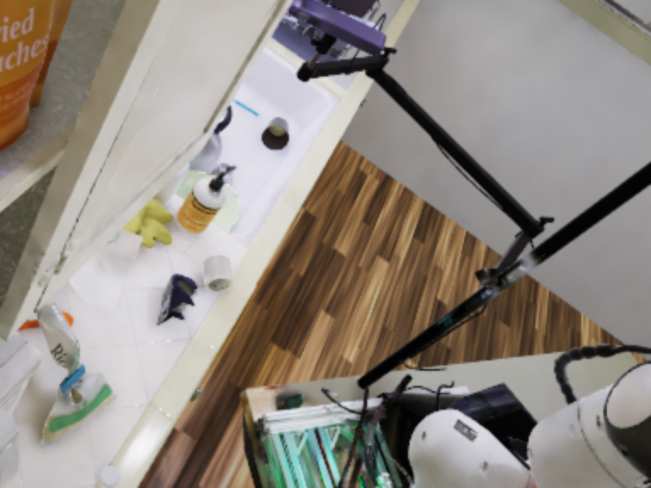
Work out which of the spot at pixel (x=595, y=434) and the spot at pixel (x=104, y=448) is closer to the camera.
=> The spot at pixel (x=595, y=434)
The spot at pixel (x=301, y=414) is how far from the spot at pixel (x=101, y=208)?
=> 69.9 cm
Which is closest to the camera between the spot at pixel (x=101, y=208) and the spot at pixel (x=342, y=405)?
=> The spot at pixel (x=101, y=208)
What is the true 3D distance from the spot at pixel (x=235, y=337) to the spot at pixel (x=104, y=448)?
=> 136.7 cm
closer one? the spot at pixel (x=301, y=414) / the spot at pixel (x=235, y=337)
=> The spot at pixel (x=301, y=414)
